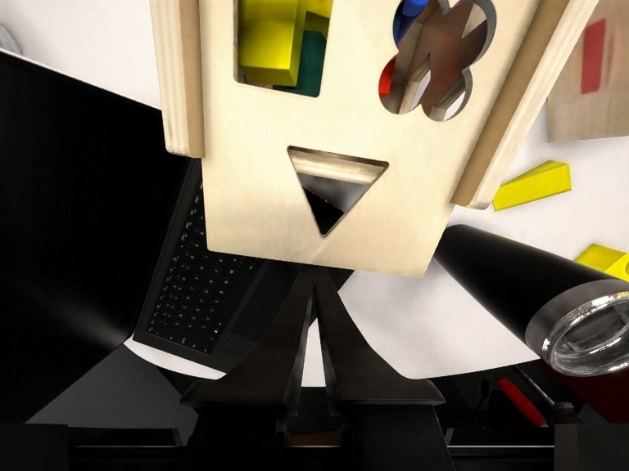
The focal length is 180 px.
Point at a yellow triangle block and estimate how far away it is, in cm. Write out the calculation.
Location: (517, 189)
Edges: (527, 171), (535, 200)
Size in the image = sqrt((535 - 527)^2 + (200 - 171)^2) = 30 px
Real size ≈ 3.3 cm
Depth = focal length * real size / size in the image = 180 * 3.3 / 30 = 19.8 cm
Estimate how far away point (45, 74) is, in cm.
8.7
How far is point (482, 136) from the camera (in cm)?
8.0
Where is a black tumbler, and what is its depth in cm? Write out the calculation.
Location: (512, 288)
Edges: (508, 330), (540, 248)
Size in the image = sqrt((540 - 508)^2 + (330 - 248)^2) = 88 px
Real size ≈ 7.0 cm
Depth = focal length * real size / size in the image = 180 * 7.0 / 88 = 14.3 cm
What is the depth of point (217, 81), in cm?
7.4
